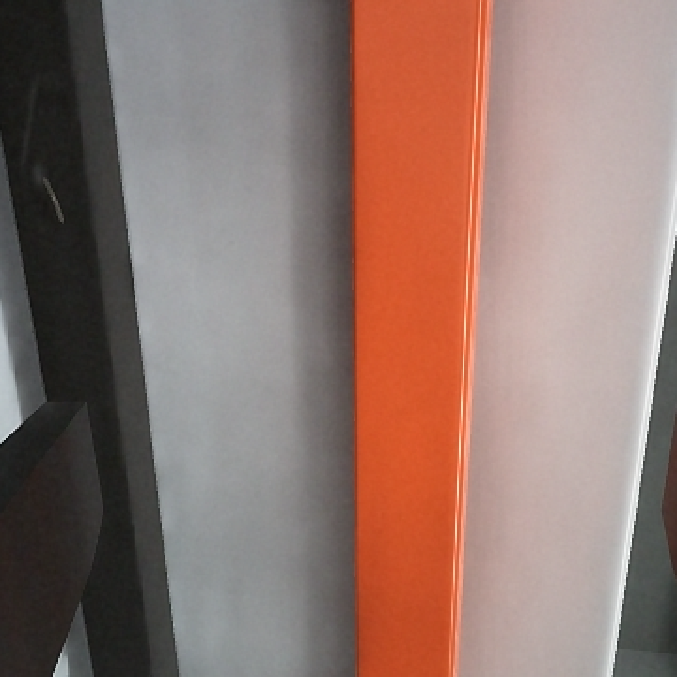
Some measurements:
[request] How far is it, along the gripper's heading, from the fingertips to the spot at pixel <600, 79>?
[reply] About 4.7 cm along the axis.
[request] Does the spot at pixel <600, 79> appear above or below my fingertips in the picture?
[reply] In the picture, the spot at pixel <600, 79> is above the fingertips.
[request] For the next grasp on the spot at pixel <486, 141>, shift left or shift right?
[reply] Looks like right.
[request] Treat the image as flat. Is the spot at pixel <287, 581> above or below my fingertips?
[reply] The spot at pixel <287, 581> appears below the fingertips in the image.
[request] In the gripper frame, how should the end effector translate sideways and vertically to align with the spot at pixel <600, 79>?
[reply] It's 3.6 cm right and 4.2 cm up in the gripper's frame.
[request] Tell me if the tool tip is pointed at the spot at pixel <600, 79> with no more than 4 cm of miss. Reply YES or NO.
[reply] NO
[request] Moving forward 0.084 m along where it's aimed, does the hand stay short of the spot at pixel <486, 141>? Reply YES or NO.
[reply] NO
